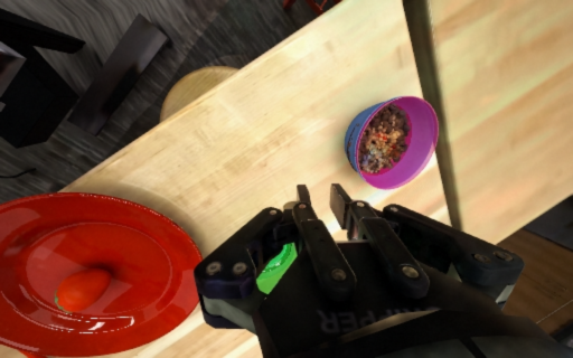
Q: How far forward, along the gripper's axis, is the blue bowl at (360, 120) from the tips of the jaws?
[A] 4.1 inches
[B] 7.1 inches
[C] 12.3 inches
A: A
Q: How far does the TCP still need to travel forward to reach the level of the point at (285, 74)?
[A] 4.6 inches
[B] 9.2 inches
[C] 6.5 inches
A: A
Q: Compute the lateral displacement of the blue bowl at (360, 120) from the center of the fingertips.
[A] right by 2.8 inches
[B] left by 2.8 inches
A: A
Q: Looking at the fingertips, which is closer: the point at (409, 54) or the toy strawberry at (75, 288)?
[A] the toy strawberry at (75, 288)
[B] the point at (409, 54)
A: B
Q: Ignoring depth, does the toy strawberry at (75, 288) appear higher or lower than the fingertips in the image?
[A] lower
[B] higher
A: A
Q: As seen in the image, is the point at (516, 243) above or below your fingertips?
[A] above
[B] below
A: B
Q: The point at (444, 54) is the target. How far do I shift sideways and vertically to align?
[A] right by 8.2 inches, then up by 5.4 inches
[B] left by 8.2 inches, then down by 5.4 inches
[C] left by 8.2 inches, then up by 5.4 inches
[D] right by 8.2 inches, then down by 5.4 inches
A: A
